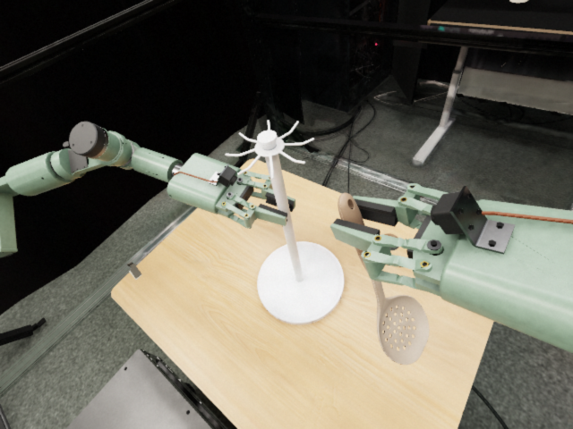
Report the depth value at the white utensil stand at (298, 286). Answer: roughly 0.670 metres
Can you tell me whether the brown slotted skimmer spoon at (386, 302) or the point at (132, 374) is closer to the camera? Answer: the brown slotted skimmer spoon at (386, 302)
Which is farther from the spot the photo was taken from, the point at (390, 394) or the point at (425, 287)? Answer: the point at (390, 394)
